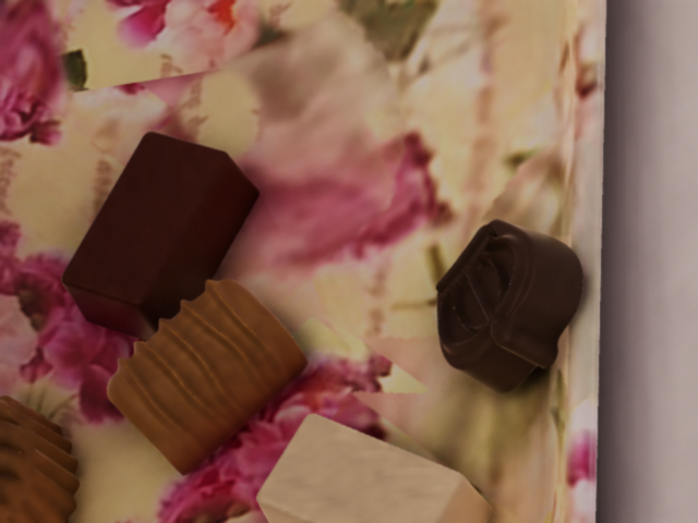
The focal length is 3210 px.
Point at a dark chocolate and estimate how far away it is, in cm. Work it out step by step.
Position in the image: (512, 283)
Edges: (471, 378), (535, 231)
Size in pixels = √((535 − 471)² + (378 − 231)²) = 160 px
Real size ≈ 2.8 cm
Depth = focal length × real size ÷ size in pixels = 3210 × 2.8 ÷ 160 = 56.2 cm
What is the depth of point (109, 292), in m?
0.582
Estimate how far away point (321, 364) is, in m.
0.576
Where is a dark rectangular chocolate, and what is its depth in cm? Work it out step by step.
Position in the image: (131, 287)
Edges: (107, 327), (212, 148)
Size in pixels = √((212 − 107)² + (327 − 148)²) = 208 px
Real size ≈ 3.8 cm
Depth = focal length × real size ÷ size in pixels = 3210 × 3.8 ÷ 208 = 58.6 cm
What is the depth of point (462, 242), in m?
0.580
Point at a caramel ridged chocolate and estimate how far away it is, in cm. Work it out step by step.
Position in the image: (237, 344)
Edges: (138, 430), (270, 310)
Size in pixels = √((270 − 138)² + (430 − 310)²) = 178 px
Real size ≈ 3.1 cm
Depth = focal length × real size ÷ size in pixels = 3210 × 3.1 ÷ 178 = 55.9 cm
